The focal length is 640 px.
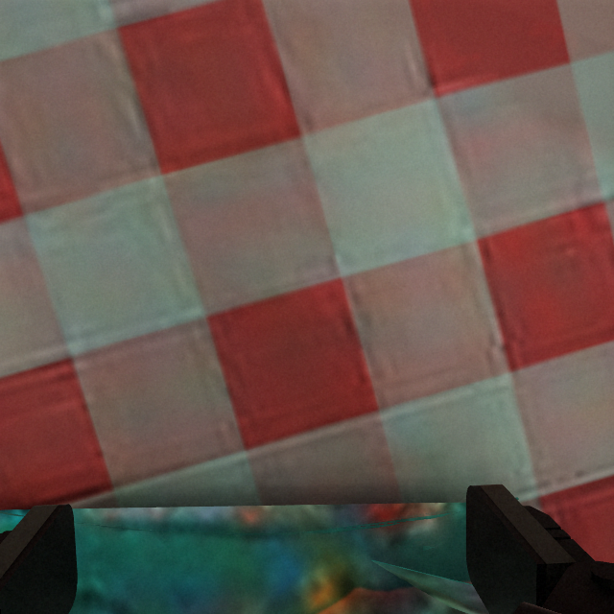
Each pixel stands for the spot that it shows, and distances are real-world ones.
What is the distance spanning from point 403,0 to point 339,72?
0.086 ft

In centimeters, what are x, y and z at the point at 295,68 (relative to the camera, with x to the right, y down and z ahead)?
(-0.3, -6.5, 17.7)

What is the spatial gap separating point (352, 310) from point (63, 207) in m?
0.085

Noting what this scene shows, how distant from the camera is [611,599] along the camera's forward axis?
92 mm

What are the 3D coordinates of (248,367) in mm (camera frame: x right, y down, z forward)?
(-17, 17, 184)

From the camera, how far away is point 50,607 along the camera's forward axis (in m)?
0.121

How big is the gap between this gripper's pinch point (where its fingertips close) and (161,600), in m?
0.052

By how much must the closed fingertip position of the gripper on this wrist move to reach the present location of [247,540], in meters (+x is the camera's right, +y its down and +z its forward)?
(-0.009, 0.016, 0.034)

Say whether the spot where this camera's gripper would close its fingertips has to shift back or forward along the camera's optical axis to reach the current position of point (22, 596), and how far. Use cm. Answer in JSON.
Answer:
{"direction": "back", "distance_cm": 3.7}

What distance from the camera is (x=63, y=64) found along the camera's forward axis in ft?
0.566

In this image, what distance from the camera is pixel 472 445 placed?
0.191 meters

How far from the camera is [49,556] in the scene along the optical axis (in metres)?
0.122

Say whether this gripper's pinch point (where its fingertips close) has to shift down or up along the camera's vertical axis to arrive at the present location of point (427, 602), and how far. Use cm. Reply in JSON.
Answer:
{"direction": "down", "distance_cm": 3.2}

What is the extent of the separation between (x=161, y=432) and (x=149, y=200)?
0.066 meters

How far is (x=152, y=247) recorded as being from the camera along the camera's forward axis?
0.179 metres

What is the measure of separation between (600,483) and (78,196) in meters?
0.174

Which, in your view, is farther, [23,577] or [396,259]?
[396,259]

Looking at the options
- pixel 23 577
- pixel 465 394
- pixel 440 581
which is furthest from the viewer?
pixel 465 394

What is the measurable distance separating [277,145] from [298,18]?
0.113ft

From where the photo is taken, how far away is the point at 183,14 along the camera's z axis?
17.3 cm

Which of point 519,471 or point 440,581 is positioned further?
point 519,471

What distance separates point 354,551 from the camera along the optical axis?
180 mm

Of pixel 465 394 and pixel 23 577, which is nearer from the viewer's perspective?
pixel 23 577

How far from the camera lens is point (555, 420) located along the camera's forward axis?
0.192 metres

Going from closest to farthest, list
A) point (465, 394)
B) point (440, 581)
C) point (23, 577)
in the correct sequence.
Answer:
1. point (23, 577)
2. point (440, 581)
3. point (465, 394)

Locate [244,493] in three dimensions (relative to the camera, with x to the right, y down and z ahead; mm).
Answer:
(-18, 54, 188)

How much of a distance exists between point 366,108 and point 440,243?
4.3cm
